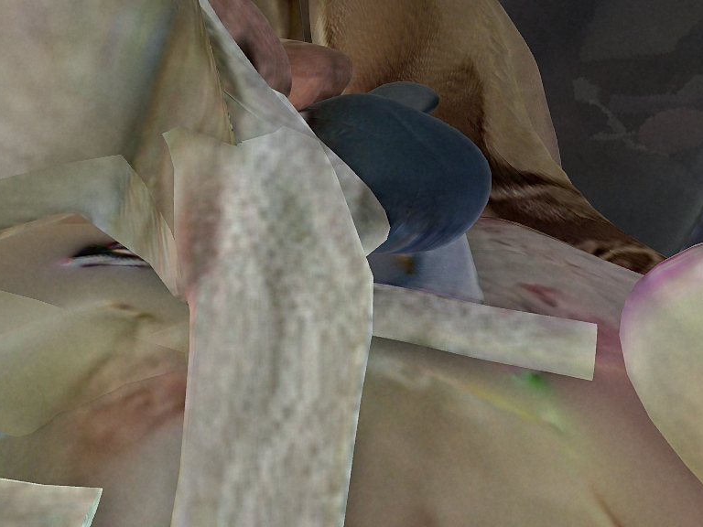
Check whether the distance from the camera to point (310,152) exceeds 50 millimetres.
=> Yes.
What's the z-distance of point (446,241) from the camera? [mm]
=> Around 120 millimetres.
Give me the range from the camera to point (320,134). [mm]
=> Around 113 millimetres.
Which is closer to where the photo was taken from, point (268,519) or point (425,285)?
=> Point (268,519).
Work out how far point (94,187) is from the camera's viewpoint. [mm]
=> Around 78 millimetres.
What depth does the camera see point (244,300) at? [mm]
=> Around 44 millimetres.
